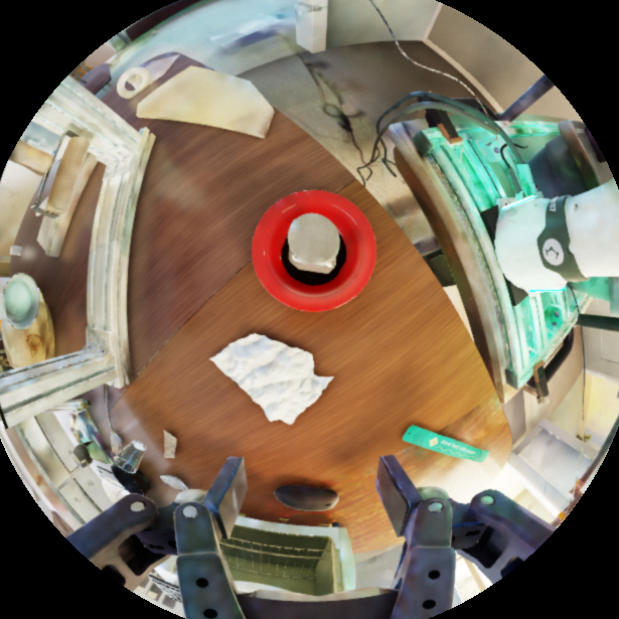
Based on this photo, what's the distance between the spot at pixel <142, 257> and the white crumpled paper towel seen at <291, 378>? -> approx. 311 mm
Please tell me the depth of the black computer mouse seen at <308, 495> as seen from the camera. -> approx. 305 mm
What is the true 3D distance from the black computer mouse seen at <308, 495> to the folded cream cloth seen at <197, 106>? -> approx. 722 mm
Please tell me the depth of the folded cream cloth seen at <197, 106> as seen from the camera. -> approx. 267 mm
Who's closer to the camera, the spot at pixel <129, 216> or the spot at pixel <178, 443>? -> the spot at pixel <129, 216>
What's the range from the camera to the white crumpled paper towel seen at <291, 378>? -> approx. 301 mm
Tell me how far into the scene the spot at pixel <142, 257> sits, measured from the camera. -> approx. 305 mm
